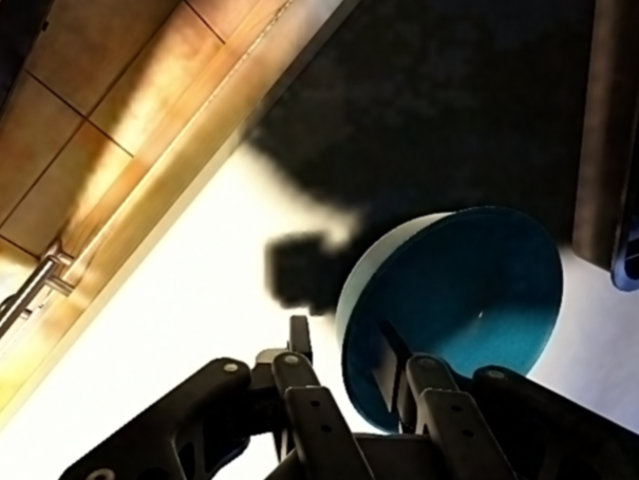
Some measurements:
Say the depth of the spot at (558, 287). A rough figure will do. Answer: 20 centimeters
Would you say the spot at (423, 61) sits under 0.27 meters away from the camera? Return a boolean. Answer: true
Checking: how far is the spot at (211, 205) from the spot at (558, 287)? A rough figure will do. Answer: 17 centimeters
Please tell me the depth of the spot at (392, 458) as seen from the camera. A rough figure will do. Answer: 9 centimeters
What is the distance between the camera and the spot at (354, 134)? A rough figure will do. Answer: 18 centimeters
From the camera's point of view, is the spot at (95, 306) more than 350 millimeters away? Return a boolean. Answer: false
